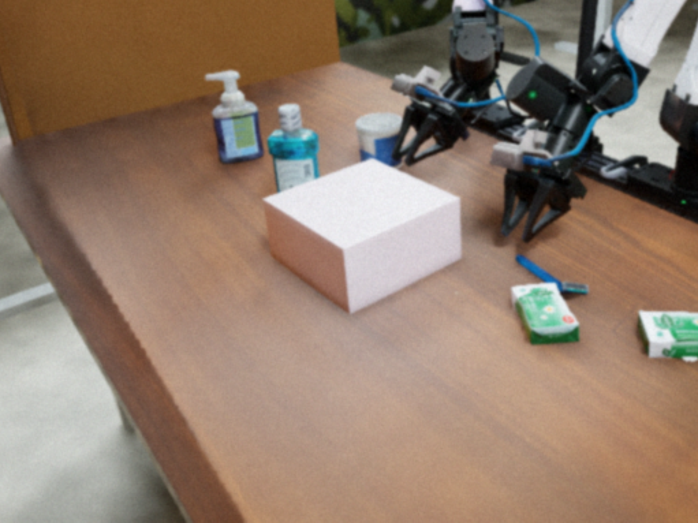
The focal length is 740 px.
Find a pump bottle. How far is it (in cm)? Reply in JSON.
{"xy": [227, 123], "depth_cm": 130.0}
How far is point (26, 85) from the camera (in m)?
1.50
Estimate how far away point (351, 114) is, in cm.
154.1
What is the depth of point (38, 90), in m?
1.51
